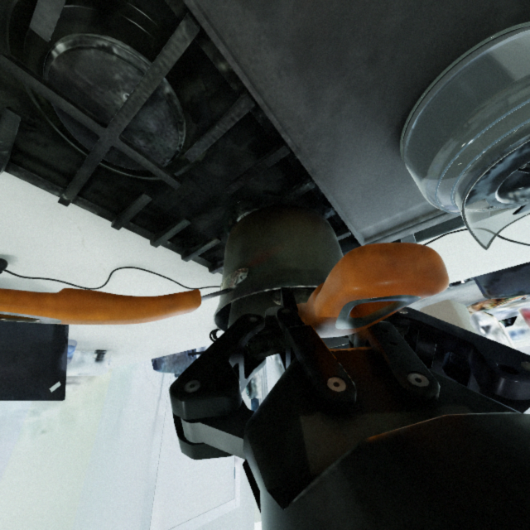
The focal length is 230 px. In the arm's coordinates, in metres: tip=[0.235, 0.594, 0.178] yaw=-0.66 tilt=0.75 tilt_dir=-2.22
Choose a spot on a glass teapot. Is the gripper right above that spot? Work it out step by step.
Glass teapot: pixel (467, 119)
Going straight down, the gripper lands at: (280, 140)
Offset right in the image: about 0.115 m
Offset up in the image: about 0.077 m
Image right, in the arm's axes = (cos(yaw), sin(yaw)) = (cos(-0.66), sin(-0.66)) = (0.790, -0.613)
Image up, in the arm's axes = (-sin(yaw), cos(yaw)) = (0.613, 0.790)
Move = offset right * image right + offset up * image up = 0.115 * (0.790, -0.613) + 0.077 * (0.613, 0.790) = (0.138, -0.010) m
New position = tip + move = (0.235, 0.594) + (0.138, -0.010) = (0.373, 0.584) m
Distance to move = sqrt(0.138^2 + (-0.010)^2) = 0.138 m
Lined up (within 0.02 m)? 0.138 >= 0.02, so no
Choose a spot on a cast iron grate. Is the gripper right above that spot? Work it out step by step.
Cast iron grate: pixel (163, 67)
Going straight down, the gripper lands at: (280, 140)
Offset right in the image: about -0.099 m
Offset up in the image: about 0.089 m
Image right, in the arm's axes = (cos(yaw), sin(yaw)) = (cos(-0.66), sin(-0.66)) = (0.790, -0.613)
Image up, in the arm's axes = (-sin(yaw), cos(yaw)) = (0.613, 0.790)
Move = offset right * image right + offset up * image up = -0.099 * (0.790, -0.613) + 0.089 * (0.613, 0.790) = (-0.024, 0.131) m
New position = tip + move = (0.235, 0.594) + (-0.024, 0.131) = (0.211, 0.725) m
Distance to move = sqrt((-0.024)^2 + 0.131^2) = 0.133 m
Lined up (within 0.02 m)? 0.133 >= 0.02, so no
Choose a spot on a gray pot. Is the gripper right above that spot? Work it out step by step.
Gray pot: pixel (257, 238)
Going straight down, the gripper lands at: (280, 140)
Offset right in the image: about -0.035 m
Offset up in the image: about -0.051 m
Image right, in the arm's axes = (cos(yaw), sin(yaw)) = (cos(-0.66), sin(-0.66)) = (0.790, -0.613)
Image up, in the arm's axes = (-sin(yaw), cos(yaw)) = (0.613, 0.790)
Move = offset right * image right + offset up * image up = -0.035 * (0.790, -0.613) + (-0.051) * (0.613, 0.790) = (-0.059, -0.019) m
New position = tip + move = (0.235, 0.594) + (-0.059, -0.019) = (0.176, 0.575) m
Distance to move = sqrt((-0.059)^2 + (-0.019)^2) = 0.062 m
Lined up (within 0.02 m)? 0.062 >= 0.02, so no
